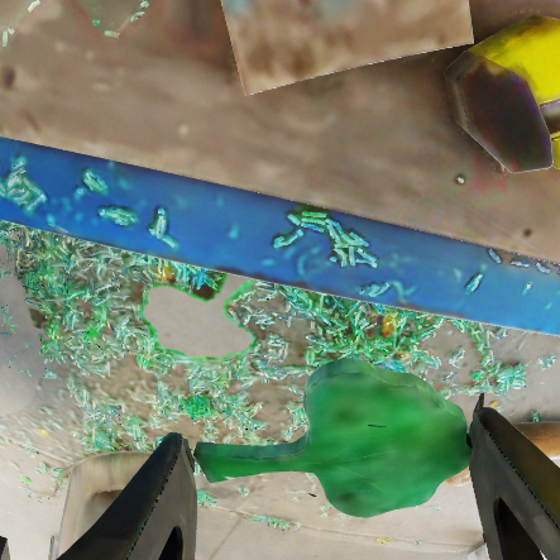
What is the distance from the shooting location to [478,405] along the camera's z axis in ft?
0.321

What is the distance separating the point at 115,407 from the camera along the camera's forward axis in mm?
264

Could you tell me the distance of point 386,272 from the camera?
0.163 meters

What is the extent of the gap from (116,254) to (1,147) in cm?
7.6

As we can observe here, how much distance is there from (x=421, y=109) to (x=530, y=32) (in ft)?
0.121

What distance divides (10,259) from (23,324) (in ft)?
0.137

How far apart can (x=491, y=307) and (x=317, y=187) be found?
0.271 feet

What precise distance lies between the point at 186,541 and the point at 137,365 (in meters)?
0.164

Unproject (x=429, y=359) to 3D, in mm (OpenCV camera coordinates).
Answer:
(74, 41, 240)

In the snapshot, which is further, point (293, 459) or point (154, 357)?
point (154, 357)

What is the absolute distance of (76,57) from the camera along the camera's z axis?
119 mm

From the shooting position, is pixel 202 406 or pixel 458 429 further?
pixel 202 406

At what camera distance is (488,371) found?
23.9 cm

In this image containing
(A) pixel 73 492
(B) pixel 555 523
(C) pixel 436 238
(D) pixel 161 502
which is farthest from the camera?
(A) pixel 73 492

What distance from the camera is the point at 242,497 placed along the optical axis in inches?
12.25

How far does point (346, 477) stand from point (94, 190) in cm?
11.2

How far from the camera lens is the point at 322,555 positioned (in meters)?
0.363

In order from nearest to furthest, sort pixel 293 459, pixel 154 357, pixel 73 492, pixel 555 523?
pixel 555 523 < pixel 293 459 < pixel 154 357 < pixel 73 492

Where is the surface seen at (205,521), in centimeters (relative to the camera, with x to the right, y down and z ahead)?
(-5.8, 17.5, 33.2)

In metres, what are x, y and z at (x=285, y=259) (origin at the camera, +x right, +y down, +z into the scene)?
(0.002, -0.007, 0.161)

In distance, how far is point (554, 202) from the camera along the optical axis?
0.456 feet

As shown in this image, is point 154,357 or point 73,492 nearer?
point 154,357

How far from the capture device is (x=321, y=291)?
16.8 cm
